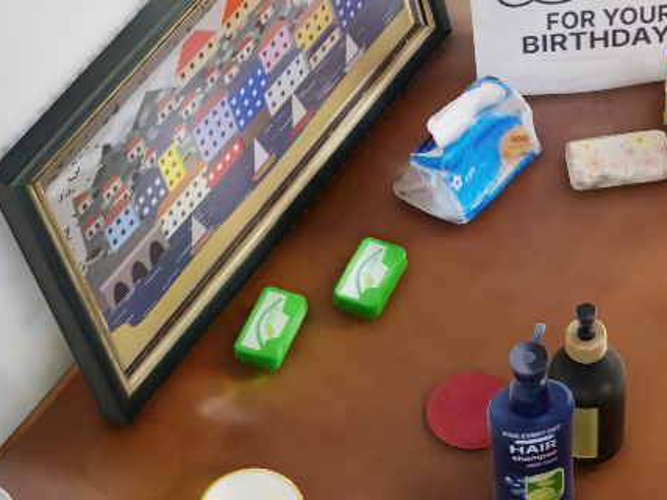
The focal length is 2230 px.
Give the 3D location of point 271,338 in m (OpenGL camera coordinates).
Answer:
(-0.063, -0.089, -2.255)

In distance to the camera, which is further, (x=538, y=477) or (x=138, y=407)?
(x=138, y=407)

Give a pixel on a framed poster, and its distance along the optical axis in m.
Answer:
[86, 207], 2.095 m

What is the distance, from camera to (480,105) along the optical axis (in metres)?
2.33

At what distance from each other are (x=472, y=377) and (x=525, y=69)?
37.9cm

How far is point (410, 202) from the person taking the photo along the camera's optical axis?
2.35 m

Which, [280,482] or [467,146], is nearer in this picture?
[280,482]

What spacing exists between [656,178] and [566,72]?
0.16 metres

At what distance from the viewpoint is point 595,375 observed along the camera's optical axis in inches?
80.95

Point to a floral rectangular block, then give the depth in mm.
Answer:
(600, 158), 2360 mm

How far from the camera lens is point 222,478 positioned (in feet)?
6.81

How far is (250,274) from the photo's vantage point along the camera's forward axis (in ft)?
7.61

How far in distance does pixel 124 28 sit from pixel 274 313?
1.168ft

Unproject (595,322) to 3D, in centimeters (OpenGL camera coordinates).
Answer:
(24.1, -6.7, -204.6)

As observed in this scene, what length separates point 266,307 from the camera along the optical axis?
7.478 ft

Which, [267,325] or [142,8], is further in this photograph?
[267,325]

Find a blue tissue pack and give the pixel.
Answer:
(486,158)

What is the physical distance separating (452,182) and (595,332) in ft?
1.07

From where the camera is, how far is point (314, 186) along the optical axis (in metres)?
2.37

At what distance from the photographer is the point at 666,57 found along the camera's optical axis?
2403 millimetres

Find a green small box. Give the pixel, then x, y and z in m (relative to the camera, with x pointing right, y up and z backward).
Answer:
[264,352], at (-0.069, -0.103, -2.245)
